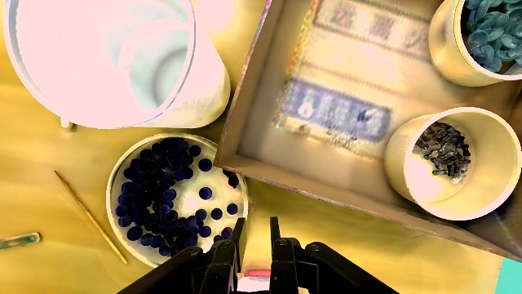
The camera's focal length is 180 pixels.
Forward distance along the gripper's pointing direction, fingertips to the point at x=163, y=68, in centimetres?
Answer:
9.0
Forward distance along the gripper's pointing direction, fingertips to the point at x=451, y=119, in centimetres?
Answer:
7.9
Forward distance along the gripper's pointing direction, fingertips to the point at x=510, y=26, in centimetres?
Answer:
6.1
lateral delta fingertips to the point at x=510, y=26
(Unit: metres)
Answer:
0.275 right
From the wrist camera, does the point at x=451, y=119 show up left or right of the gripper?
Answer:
right
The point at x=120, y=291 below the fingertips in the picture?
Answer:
yes
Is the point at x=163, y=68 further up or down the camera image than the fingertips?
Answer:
up
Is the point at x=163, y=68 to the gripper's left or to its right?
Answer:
left
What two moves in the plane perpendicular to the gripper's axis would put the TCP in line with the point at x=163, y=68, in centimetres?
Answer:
13.1 left, 17.1 up
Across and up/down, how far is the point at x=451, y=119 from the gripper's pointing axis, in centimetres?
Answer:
23.6 right, 10.1 up
